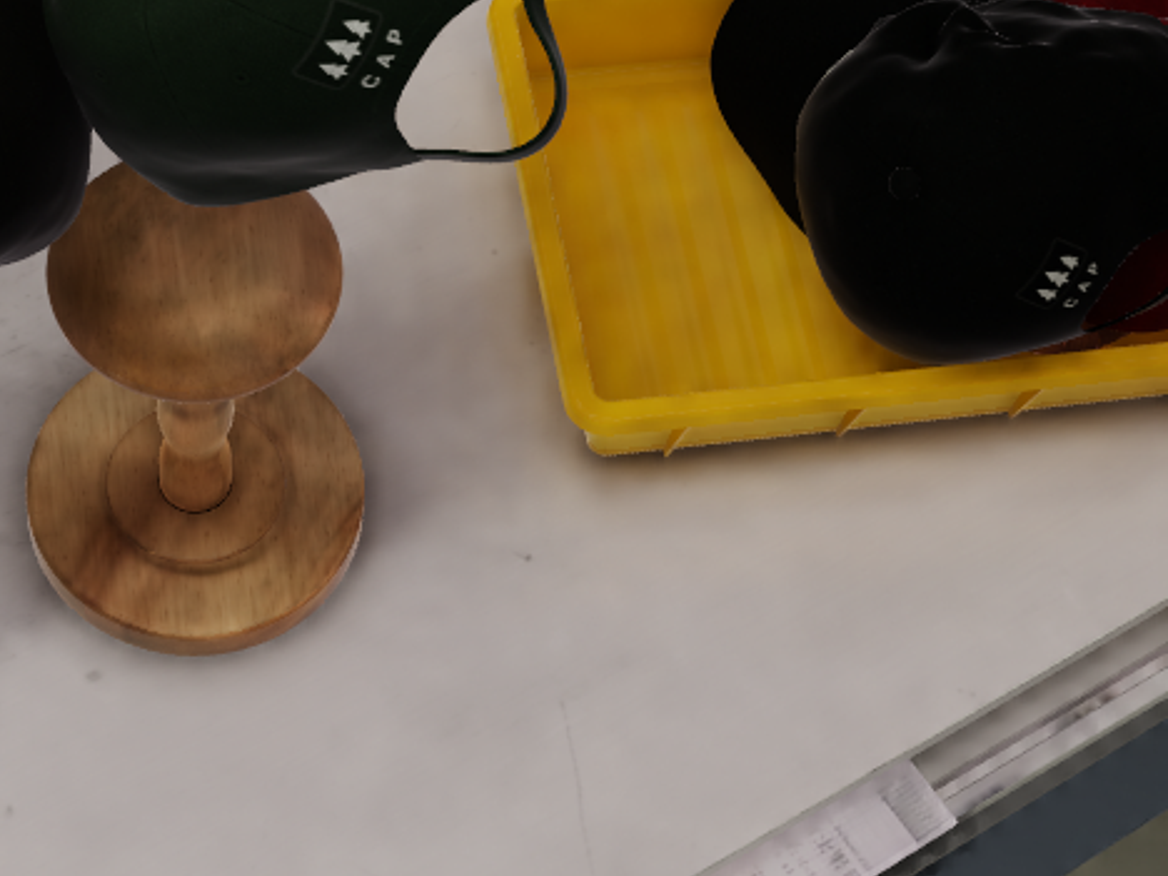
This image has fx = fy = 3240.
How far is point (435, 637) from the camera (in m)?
1.485
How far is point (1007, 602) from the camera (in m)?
1.507
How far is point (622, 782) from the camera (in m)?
1.453
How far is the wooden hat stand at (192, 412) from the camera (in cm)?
150.8
